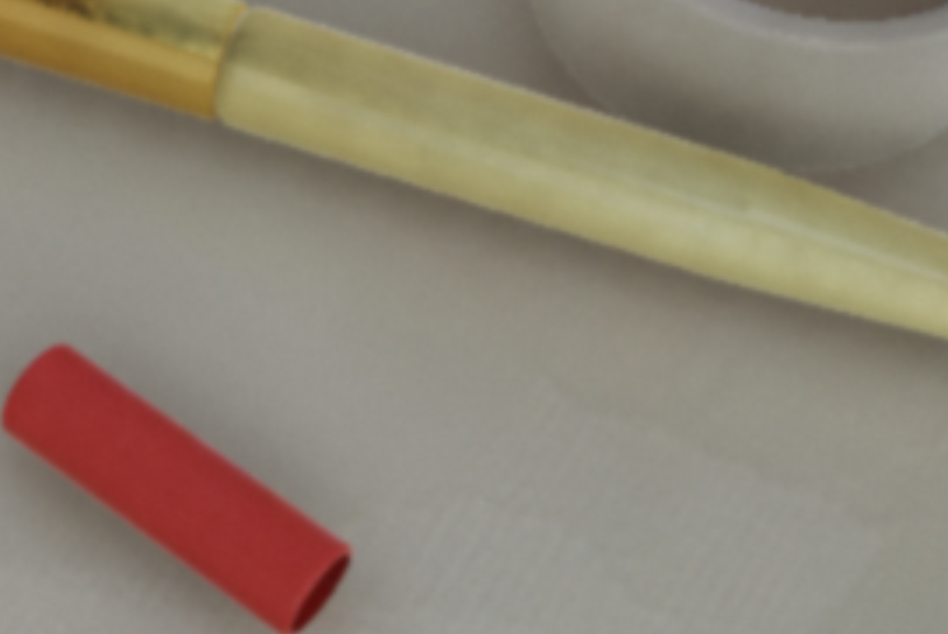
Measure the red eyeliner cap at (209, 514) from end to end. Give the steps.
Real size ≈ 3.1 cm
Edges: (19, 378), (328, 599)
Size in the image = sqrt((328 - 19)^2 + (599 - 378)^2) = 380 px
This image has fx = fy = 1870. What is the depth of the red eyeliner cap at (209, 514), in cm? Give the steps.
Distance = focal length * real size / size in the image = 1870 * 3.1 / 380 = 15.3 cm
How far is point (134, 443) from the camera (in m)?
0.15
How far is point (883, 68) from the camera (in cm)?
16.6
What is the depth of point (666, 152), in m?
0.17
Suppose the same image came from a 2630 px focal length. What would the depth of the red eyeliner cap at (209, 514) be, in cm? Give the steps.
Distance = focal length * real size / size in the image = 2630 * 3.1 / 380 = 21.5 cm
